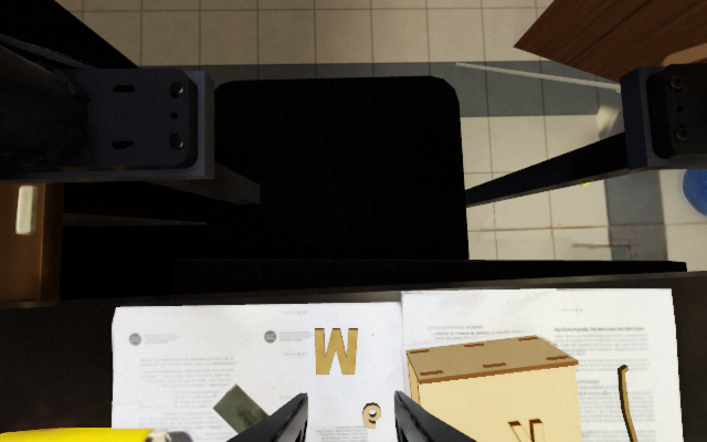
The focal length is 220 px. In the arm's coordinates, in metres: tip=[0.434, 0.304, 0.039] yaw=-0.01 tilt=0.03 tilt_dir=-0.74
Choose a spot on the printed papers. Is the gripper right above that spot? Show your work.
Printed papers: pixel (220, 350)
Where the gripper would land: (351, 362)
Gap right in the picture ~ -0.096 m
Gap up in the picture ~ 0.008 m
Picture right, in the arm's axes = (cos(yaw), sin(yaw)) = (cos(-0.01), sin(-0.01)) = (1.000, -0.010)
Picture up, in the arm's axes = (-sin(yaw), cos(yaw)) = (0.010, 1.000)
Move = gap right * picture right + gap up * picture up = -0.096 * (1.000, -0.010) + 0.008 * (0.010, 1.000) = (-0.096, 0.009) m
Goal = tip + move = (0.434, 0.304) + (-0.096, 0.009) = (0.338, 0.313) m
Length of the move = sqrt((-0.096)**2 + 0.009**2) = 0.096 m
Lined up (within 0.02 m)? 0.096 >= 0.02, so no
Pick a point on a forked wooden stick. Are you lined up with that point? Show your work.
Forked wooden stick: pixel (624, 401)
Where the gripper would land: (351, 362)
Gap right in the picture ~ 0.201 m
Gap up in the picture ~ -0.031 m
Picture right, in the arm's axes = (cos(yaw), sin(yaw)) = (cos(-0.01), sin(-0.01)) = (1.000, -0.010)
Picture up, in the arm's axes = (-sin(yaw), cos(yaw)) = (0.010, 1.000)
Move = gap right * picture right + gap up * picture up = 0.201 * (1.000, -0.010) + (-0.031) * (0.010, 1.000) = (0.201, -0.033) m
Goal = tip + move = (0.434, 0.304) + (0.201, -0.033) = (0.635, 0.271) m
Length of the move = sqrt(0.201**2 + (-0.033)**2) = 0.204 m
Lined up (within 0.02 m)? 0.204 >= 0.02, so no
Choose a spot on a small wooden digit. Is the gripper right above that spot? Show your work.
Small wooden digit: pixel (371, 421)
Where the gripper would land: (351, 362)
Gap right in the picture ~ 0.014 m
Gap up in the picture ~ -0.043 m
Picture right, in the arm's axes = (cos(yaw), sin(yaw)) = (cos(-0.01), sin(-0.01)) = (1.000, -0.010)
Picture up, in the arm's axes = (-sin(yaw), cos(yaw)) = (0.010, 1.000)
Move = gap right * picture right + gap up * picture up = 0.014 * (1.000, -0.010) + (-0.043) * (0.010, 1.000) = (0.014, -0.043) m
Goal = tip + move = (0.434, 0.304) + (0.014, -0.043) = (0.448, 0.261) m
Length of the move = sqrt(0.014**2 + (-0.043)**2) = 0.045 m
Lined up (within 0.02 m)? 0.045 >= 0.02, so no
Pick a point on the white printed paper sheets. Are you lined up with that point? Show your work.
White printed paper sheets: pixel (607, 345)
Where the gripper would land: (351, 362)
Gap right in the picture ~ 0.194 m
Gap up in the picture ~ 0.008 m
Picture right, in the arm's axes = (cos(yaw), sin(yaw)) = (cos(-0.01), sin(-0.01)) = (1.000, -0.010)
Picture up, in the arm's axes = (-sin(yaw), cos(yaw)) = (0.010, 1.000)
Move = gap right * picture right + gap up * picture up = 0.194 * (1.000, -0.010) + 0.008 * (0.010, 1.000) = (0.194, 0.006) m
Goal = tip + move = (0.434, 0.304) + (0.194, 0.006) = (0.628, 0.310) m
Length of the move = sqrt(0.194**2 + 0.006**2) = 0.194 m
Lined up (within 0.02 m)? 0.194 >= 0.02, so no
